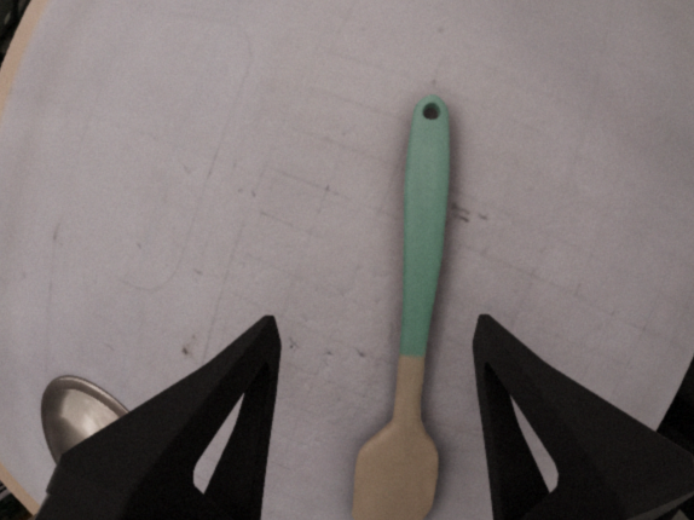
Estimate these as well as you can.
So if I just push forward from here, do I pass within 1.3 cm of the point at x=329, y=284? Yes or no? no
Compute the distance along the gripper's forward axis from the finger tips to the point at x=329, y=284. 4.2 cm
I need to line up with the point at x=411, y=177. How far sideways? right 1.4 cm
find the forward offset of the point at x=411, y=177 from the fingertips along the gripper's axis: 5.5 cm
